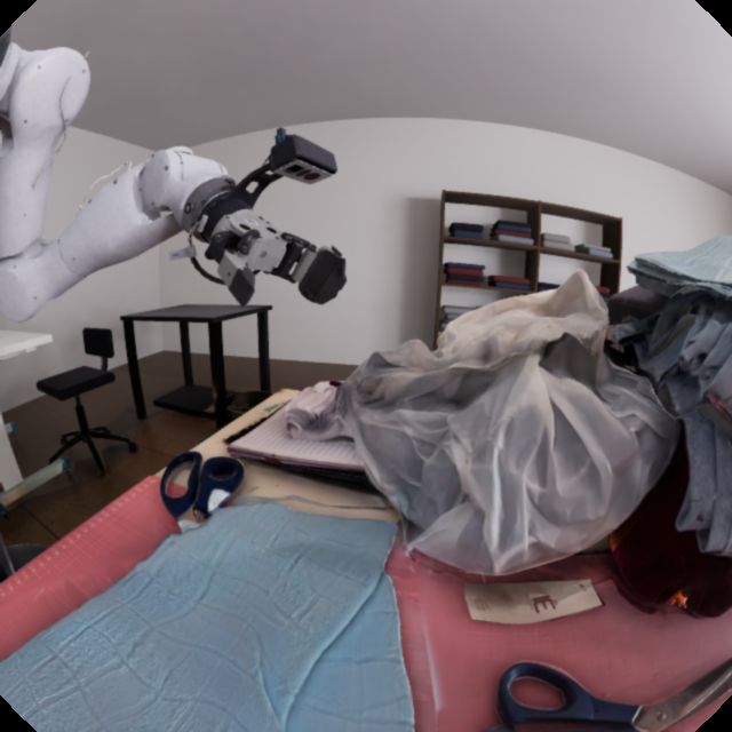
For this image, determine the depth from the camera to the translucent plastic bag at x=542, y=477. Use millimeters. 173 millimetres
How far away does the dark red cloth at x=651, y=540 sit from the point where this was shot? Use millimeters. 146 millimetres
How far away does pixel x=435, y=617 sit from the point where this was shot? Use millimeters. 180 millimetres
